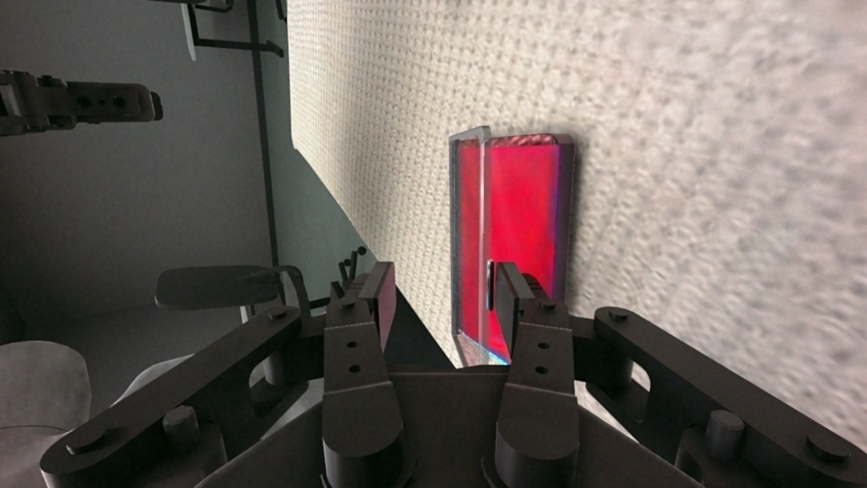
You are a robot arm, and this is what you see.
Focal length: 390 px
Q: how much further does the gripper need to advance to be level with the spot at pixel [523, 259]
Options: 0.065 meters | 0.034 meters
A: 0.034 meters
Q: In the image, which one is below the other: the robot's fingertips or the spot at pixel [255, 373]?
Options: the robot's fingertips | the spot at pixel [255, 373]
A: the spot at pixel [255, 373]
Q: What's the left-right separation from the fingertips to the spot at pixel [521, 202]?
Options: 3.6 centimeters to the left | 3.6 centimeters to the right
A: 3.6 centimeters to the right
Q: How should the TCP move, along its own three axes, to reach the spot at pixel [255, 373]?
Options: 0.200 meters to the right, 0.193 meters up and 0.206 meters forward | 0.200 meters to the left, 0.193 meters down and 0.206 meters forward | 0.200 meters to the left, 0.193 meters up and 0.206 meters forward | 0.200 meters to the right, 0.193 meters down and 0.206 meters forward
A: 0.200 meters to the left, 0.193 meters down and 0.206 meters forward
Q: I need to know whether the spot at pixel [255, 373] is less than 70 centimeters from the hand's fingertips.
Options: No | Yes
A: Yes
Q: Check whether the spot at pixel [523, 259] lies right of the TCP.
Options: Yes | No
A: Yes
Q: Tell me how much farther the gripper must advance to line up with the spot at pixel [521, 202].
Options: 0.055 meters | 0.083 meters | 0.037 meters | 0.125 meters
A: 0.037 meters
